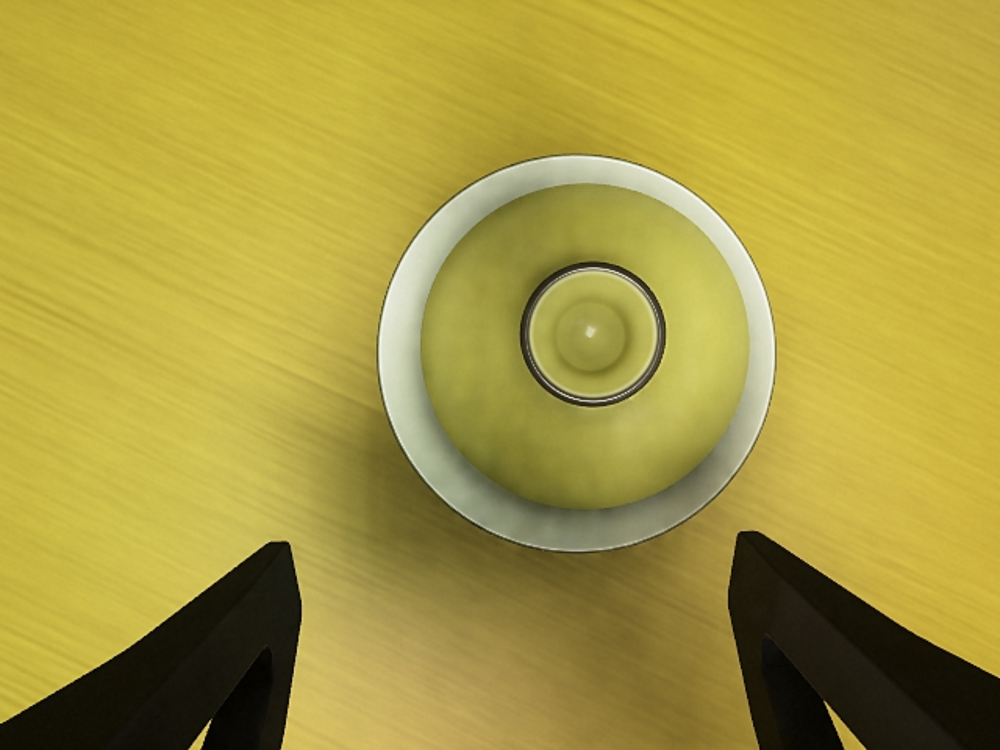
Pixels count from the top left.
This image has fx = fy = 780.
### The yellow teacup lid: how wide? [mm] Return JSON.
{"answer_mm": 74}

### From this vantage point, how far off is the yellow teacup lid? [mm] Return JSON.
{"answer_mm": 151}

